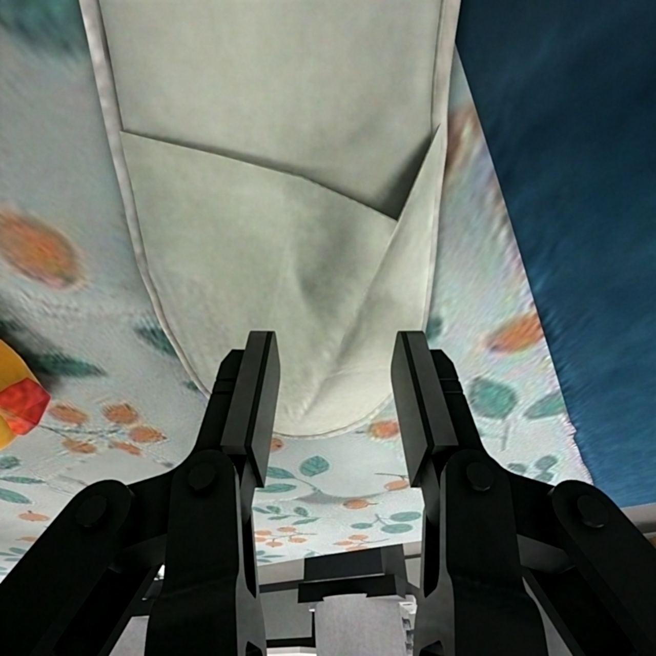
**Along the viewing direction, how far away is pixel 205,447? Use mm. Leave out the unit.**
78

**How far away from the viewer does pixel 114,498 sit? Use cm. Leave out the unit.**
6.5

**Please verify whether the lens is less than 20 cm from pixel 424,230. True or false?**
true

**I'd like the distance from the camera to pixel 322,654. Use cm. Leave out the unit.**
54.4

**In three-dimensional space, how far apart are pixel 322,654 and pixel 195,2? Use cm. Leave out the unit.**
74.3

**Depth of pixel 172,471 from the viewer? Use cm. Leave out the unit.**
7.4

